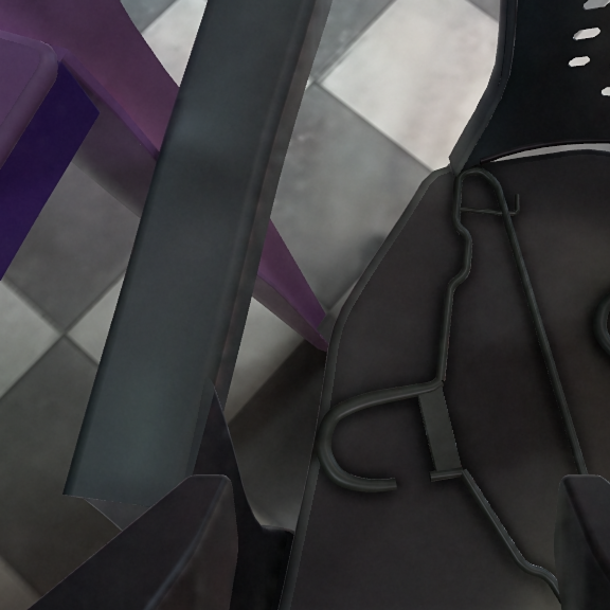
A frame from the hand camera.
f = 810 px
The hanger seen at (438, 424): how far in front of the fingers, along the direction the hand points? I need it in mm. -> 369 millimetres
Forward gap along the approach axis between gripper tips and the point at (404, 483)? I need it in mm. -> 347 millimetres
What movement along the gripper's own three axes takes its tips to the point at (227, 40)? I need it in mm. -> 81 millimetres to the left, 10 millimetres up, 319 millimetres forward
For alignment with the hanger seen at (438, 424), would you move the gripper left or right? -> right
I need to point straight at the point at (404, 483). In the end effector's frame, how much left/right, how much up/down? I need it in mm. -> 1 millimetre to the left, 262 millimetres down
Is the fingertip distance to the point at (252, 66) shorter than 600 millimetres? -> yes
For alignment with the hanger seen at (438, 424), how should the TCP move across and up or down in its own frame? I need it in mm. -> 22 millimetres to the right, 232 millimetres down
